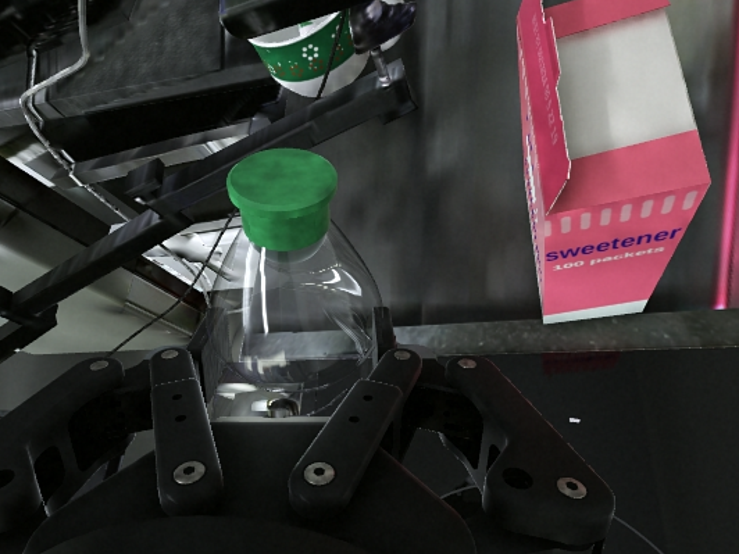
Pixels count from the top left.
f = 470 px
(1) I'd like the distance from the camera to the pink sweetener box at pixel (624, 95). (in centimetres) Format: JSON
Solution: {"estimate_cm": 22.2}
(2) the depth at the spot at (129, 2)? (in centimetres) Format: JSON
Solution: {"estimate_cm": 74.3}
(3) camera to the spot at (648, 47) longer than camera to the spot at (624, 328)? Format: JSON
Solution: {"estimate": false}
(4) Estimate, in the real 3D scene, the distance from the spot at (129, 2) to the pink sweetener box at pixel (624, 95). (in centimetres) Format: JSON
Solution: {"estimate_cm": 80.5}
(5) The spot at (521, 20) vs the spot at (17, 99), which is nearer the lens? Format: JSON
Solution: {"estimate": "spot at (521, 20)"}
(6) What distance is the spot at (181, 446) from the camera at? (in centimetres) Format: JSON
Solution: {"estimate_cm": 9.4}
